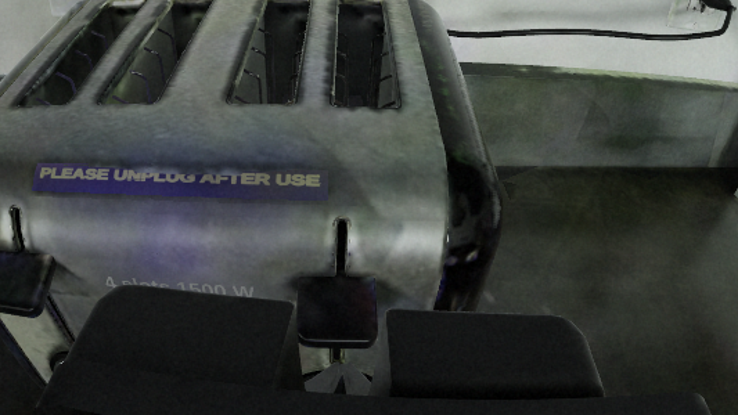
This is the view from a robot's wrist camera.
Operator: distance left right from fingers to the point at x=585, y=47, in inches? Roughly is fine.
Robot: Right: 8 inches
Operator: To grab the point at x=208, y=49, do I steer left or right?
Robot: Left
Operator: The point at x=208, y=49 — how far ahead of the fingertips along the approach axis, in inches? Roughly is fine.
Robot: 7 inches
Operator: How much further along its pointing direction must the tool tip go to reach the level of the point at x=405, y=224, in inches? Roughly is fine.
Robot: 3 inches
Operator: Which way should the end effector shift to line up with the point at x=405, y=224, left or right?
Robot: Right
Operator: Project the fingertip-to-point at x=585, y=47 vector onto the approach axis: how long is it, in inches? Roughly is fine.
Robot: 15 inches
Operator: Please report the up or down distance, in the wrist camera image, between the gripper's pointing line and the point at x=208, y=49. Report lengths in inches. Roughly is fine.
Robot: Up: 2 inches
